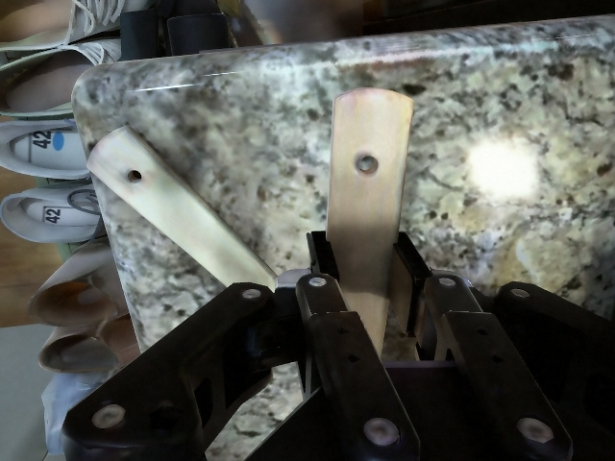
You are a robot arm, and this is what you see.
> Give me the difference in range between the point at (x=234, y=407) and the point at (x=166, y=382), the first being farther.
approx. 29 mm
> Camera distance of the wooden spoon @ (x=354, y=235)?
approx. 157 mm
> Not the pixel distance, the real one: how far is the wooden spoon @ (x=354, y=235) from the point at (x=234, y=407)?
approx. 69 mm
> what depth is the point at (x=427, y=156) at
approx. 228 mm
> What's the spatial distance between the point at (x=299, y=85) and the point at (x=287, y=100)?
approx. 8 mm
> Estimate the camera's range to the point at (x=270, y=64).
approx. 210 mm
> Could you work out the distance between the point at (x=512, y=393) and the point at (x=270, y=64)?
approx. 174 mm
